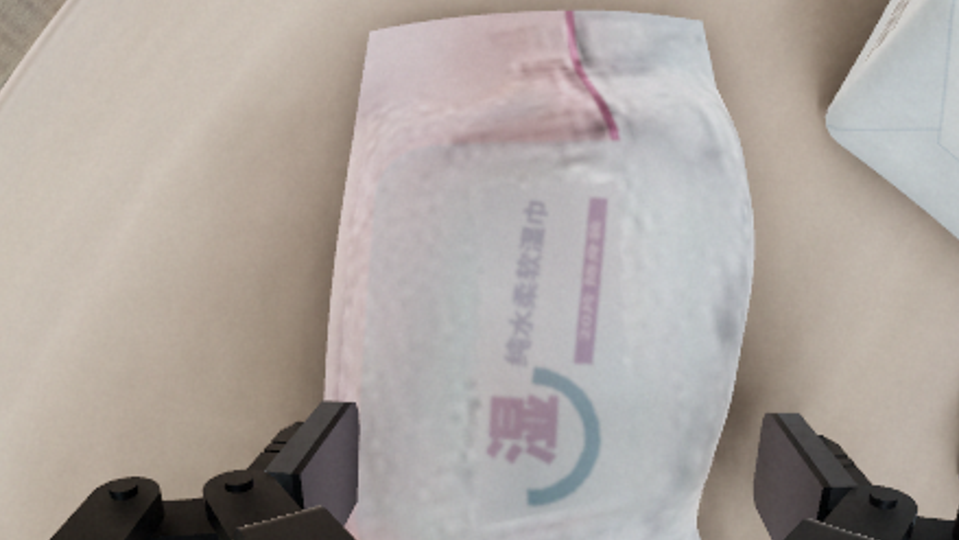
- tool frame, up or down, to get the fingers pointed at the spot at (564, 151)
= up
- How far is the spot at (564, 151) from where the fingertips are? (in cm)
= 6.2
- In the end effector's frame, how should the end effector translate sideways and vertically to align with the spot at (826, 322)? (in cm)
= 7.0 right / 1.9 up
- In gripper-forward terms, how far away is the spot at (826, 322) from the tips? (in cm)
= 3.1
